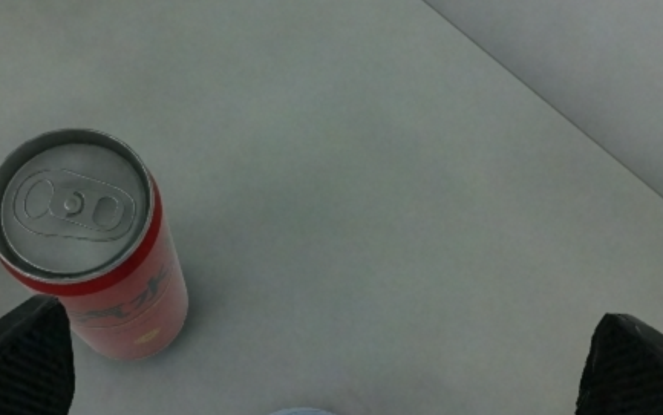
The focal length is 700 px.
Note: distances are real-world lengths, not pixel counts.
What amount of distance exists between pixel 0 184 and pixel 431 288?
0.231 m

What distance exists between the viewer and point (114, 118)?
0.393m

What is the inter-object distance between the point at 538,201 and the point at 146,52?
0.806 feet

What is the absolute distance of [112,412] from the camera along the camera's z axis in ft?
1.099

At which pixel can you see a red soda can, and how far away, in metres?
(57, 189), 0.224 metres

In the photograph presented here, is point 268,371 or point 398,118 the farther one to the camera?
point 398,118

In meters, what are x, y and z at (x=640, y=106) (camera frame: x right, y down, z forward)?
(0.164, -0.054, 0.384)

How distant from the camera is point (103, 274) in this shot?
0.710 ft

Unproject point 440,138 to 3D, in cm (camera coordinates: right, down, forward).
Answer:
(6.3, -4.1, 41.4)

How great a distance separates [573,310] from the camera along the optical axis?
38.5 cm

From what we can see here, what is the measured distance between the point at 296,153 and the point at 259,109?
3.6 centimetres

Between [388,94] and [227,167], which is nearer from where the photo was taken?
[227,167]

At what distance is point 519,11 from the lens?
0.399 m

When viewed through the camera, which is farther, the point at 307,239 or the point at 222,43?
the point at 222,43

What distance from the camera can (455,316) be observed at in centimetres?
37.5

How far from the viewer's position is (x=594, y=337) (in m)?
0.121

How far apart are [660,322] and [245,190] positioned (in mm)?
236

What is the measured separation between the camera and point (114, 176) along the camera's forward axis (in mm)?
228
